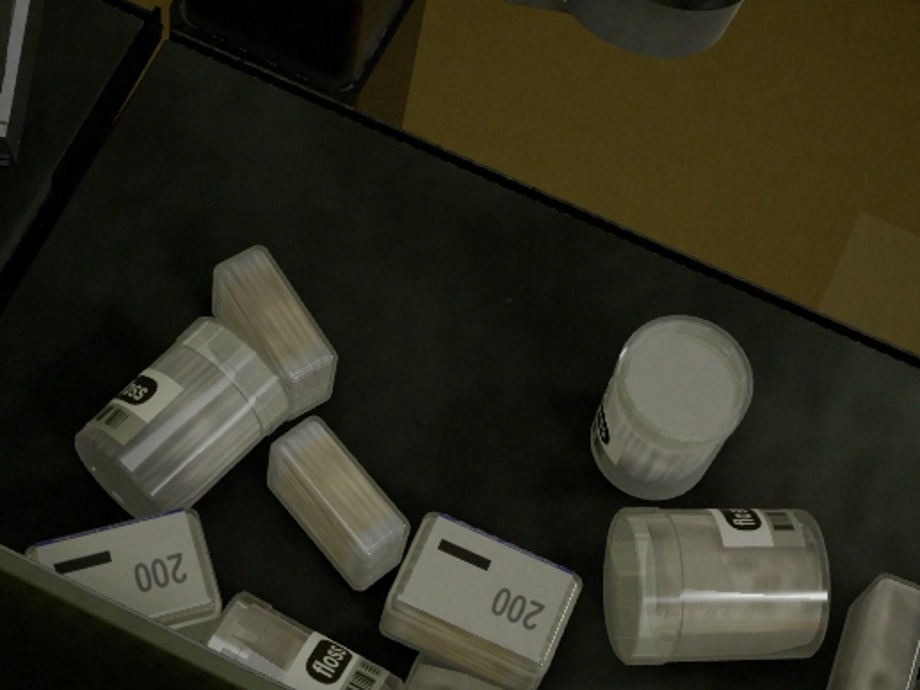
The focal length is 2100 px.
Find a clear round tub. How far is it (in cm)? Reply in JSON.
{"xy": [185, 424], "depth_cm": 94.3}
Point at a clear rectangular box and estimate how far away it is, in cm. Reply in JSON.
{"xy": [367, 518], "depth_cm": 94.4}
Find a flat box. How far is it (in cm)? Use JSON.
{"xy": [874, 657], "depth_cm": 94.1}
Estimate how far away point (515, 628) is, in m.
0.929
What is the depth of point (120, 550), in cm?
91.8
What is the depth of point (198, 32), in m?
1.586
